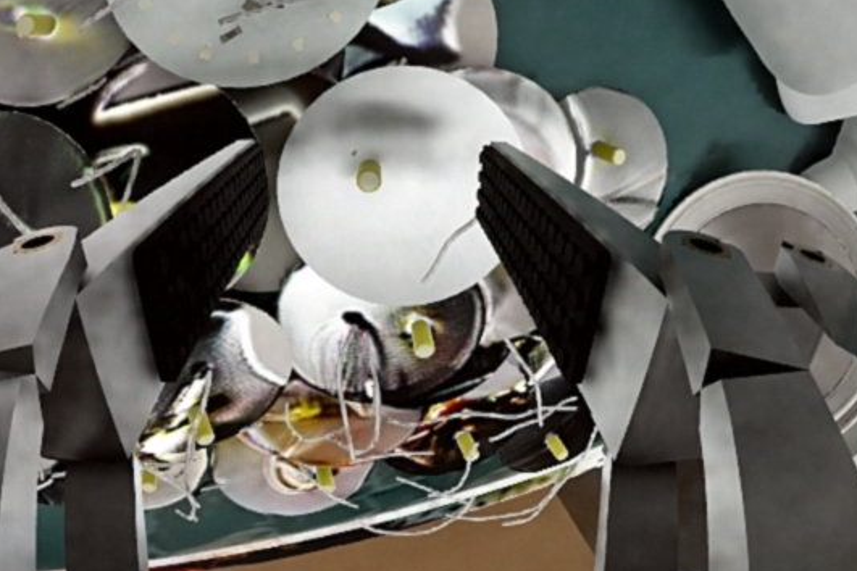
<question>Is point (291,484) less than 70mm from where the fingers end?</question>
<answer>no</answer>
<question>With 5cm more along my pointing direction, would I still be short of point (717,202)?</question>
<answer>yes</answer>
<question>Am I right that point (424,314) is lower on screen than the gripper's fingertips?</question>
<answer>Yes.</answer>
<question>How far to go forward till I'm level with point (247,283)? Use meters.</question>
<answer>Around 0.030m forward.</answer>
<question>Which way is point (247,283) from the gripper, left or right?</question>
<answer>The answer is left.</answer>
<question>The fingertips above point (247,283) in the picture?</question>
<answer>Yes.</answer>
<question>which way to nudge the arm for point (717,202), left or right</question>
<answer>I'd say right.</answer>
